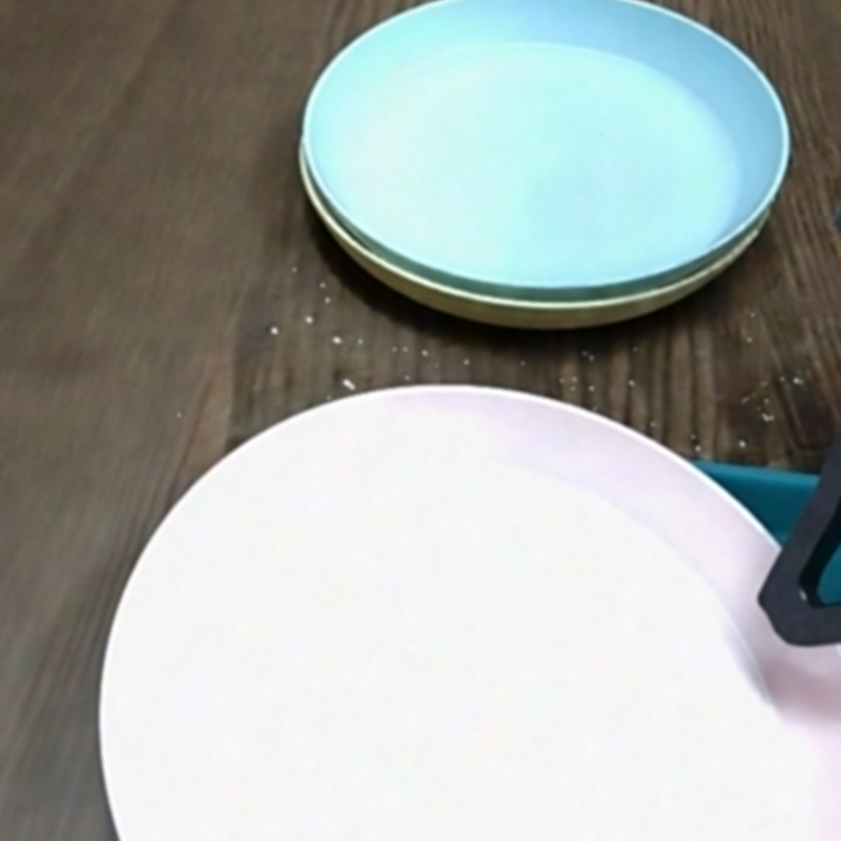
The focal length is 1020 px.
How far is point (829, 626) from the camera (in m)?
0.24
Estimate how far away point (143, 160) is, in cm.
43.9
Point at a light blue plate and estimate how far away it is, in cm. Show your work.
Pixel: (622, 138)
Edges: (305, 145), (787, 145)
Size in pixels = 787 - 305 = 482 px
Physical size: about 18.4 cm
Depth = focal length * physical size / size in pixels = 1020 * 18.4 / 482 = 38.9 cm
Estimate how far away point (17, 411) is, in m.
0.35
